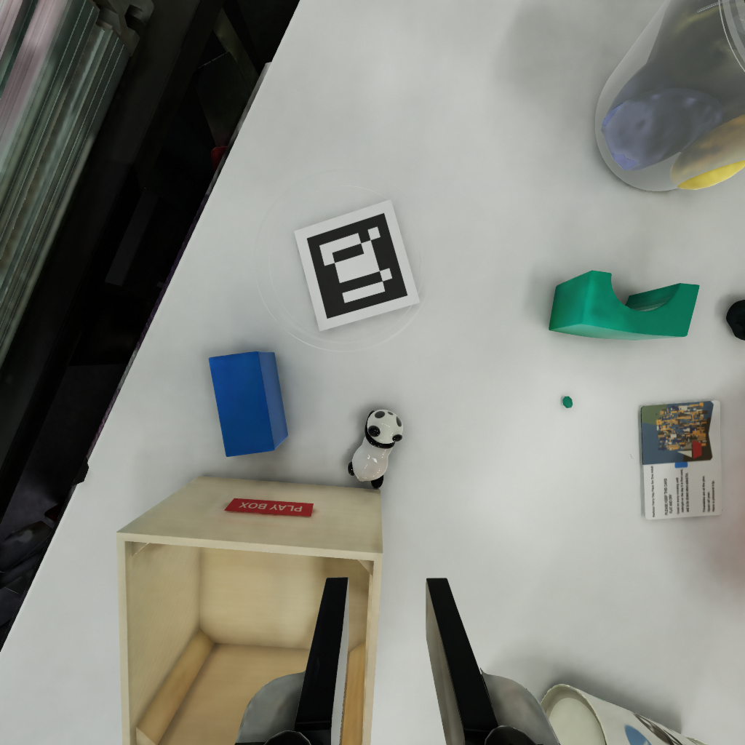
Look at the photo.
which direction should the robot hand go, and how much, to face the printed paper card at (668, 449) straight on
Give it in centimeters. -> Right by 20.1 cm, up by 1.7 cm
Going 9.2 cm along the direction the fingers point: short of the green arch block at (656, 316) still? Write 1 for yes and 0 for no. -> 0
Is the spot at (164, 658) positioned to the left or right of the gripper in this frame? -> Left
How far must I translate sideways so my jaws align with the square marker at (355, 269), in centimeters? -> Left by 1.6 cm
In the left-right direction, how far is the green arch block at (656, 316) from the fingers, in centimeters? -> Right by 15.7 cm
Distance the end effector must still advance to come level with the square marker at (355, 269), in centimeters? -> Around 10.0 cm
I need to center on the blue block at (252, 425). Shift left or right? -> Left
